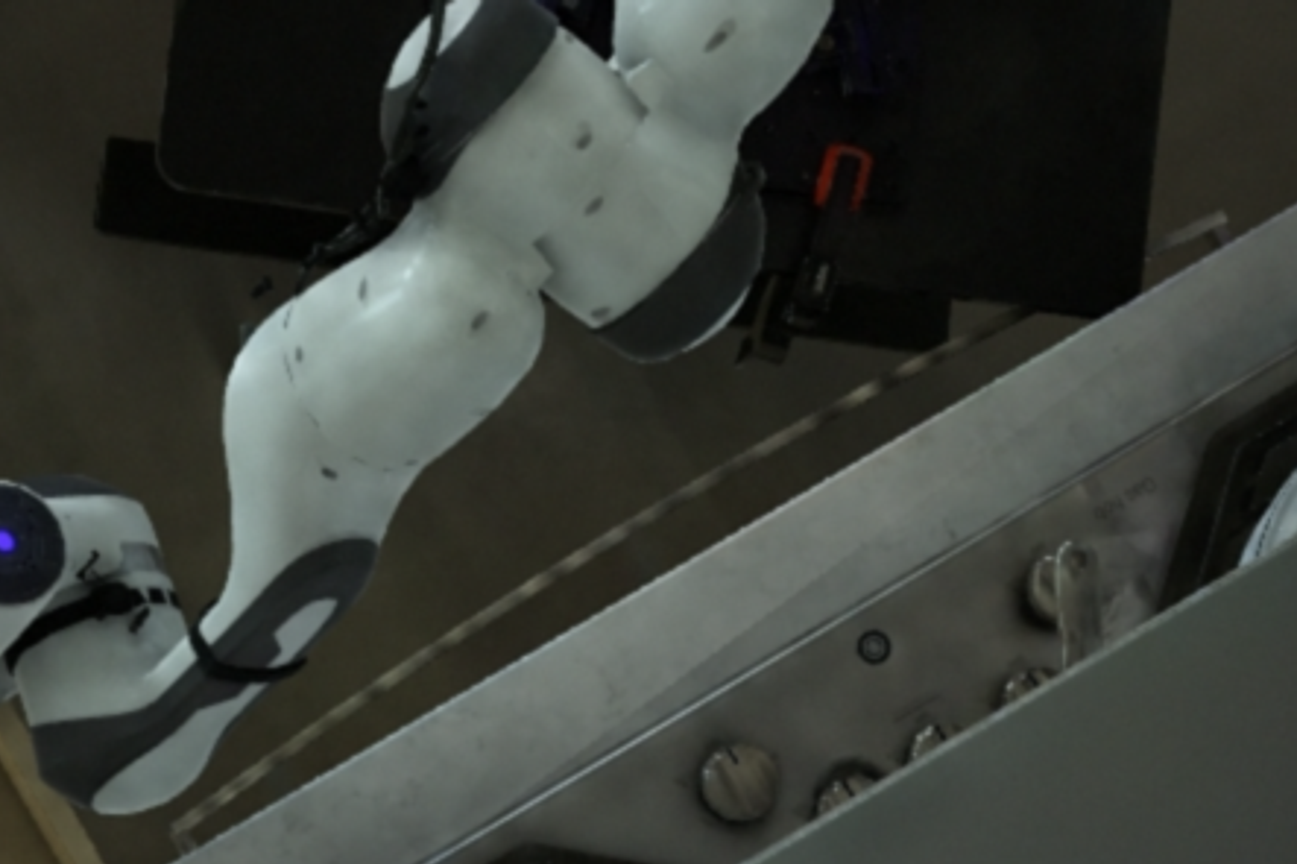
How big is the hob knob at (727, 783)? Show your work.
Physical span ≈ 4.6 cm
Endpoints: (696, 783), (778, 783)
Span in the image = 778 - 696 = 82 px
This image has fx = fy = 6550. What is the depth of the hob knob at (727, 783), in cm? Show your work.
Distance = focal length · physical span / span in the image = 6550 · 4.6 / 82 = 367.4 cm
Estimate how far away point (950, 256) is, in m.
3.954
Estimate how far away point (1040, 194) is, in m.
3.966
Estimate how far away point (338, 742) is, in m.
4.615
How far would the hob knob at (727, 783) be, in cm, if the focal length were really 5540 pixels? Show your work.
Distance = focal length · physical span / span in the image = 5540 · 4.6 / 82 = 310.8 cm
